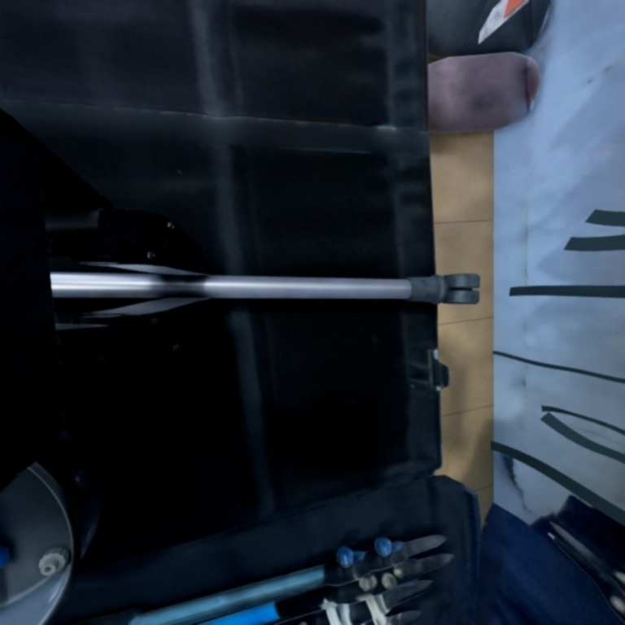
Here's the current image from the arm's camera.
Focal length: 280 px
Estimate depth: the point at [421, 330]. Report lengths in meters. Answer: approximately 0.237 metres
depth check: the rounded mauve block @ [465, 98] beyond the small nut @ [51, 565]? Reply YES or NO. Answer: YES
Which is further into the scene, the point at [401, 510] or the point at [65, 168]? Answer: the point at [401, 510]
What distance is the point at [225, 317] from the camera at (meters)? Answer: approximately 0.198 metres
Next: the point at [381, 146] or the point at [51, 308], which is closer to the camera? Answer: the point at [51, 308]
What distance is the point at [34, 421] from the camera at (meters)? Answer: approximately 0.063 metres
